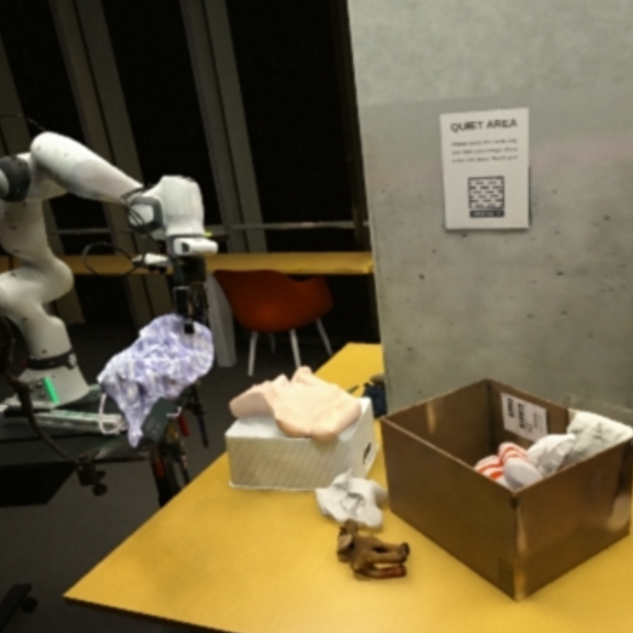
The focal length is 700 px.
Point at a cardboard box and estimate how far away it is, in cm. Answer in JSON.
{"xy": [487, 529], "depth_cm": 144.7}
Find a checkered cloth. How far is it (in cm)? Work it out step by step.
Location: (143, 374)
Opposite edges: (117, 354), (178, 396)
Apparent size = sqrt((178 - 117)^2 + (396 - 354)^2) = 74 px
Actual size ≈ 15.1 cm
Distance = focal length * actual size / apparent size = 700 * 15.1 / 74 = 142.8 cm
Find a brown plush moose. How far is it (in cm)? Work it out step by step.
Location: (364, 545)
Opposite edges: (337, 538), (406, 569)
Apparent size = sqrt((406 - 337)^2 + (569 - 538)^2) = 76 px
Actual size ≈ 18.0 cm
Distance = focal length * actual size / apparent size = 700 * 18.0 / 76 = 165.8 cm
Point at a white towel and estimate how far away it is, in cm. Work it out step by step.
Location: (353, 493)
Opposite edges: (316, 490), (380, 503)
Apparent size = sqrt((380 - 316)^2 + (503 - 490)^2) = 65 px
Actual size ≈ 17.1 cm
Distance = focal length * actual size / apparent size = 700 * 17.1 / 65 = 184.2 cm
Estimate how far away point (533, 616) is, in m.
1.409
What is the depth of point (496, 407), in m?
1.871
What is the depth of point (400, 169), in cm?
182.6
